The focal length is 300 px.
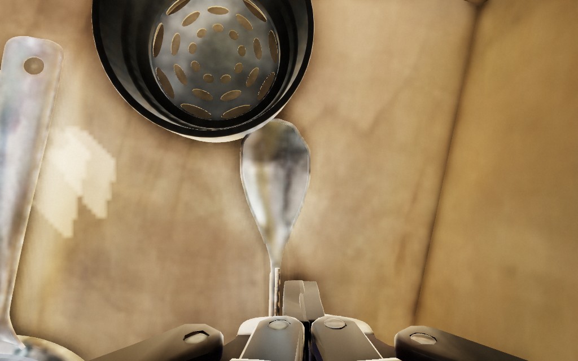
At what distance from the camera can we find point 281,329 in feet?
0.222

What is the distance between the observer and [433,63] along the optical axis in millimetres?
128

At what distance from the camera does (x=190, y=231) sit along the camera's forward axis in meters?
0.111

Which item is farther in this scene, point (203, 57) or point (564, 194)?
point (203, 57)

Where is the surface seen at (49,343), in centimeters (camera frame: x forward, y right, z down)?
(9.8, -7.9, 5.4)

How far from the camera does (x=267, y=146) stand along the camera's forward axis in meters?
0.109

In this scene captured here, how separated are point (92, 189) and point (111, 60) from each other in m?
0.046

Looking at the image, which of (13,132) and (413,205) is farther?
(413,205)

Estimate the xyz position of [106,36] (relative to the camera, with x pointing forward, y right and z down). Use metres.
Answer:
(0.085, -0.052, -0.041)

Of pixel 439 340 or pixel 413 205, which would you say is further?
pixel 413 205

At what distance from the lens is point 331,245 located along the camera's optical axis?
0.121 metres

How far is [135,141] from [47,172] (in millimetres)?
30

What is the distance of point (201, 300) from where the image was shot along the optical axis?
112mm

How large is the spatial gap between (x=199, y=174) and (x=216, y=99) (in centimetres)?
2.8

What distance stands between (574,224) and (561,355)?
33mm

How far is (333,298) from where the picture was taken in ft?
0.397

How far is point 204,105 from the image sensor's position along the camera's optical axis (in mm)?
106
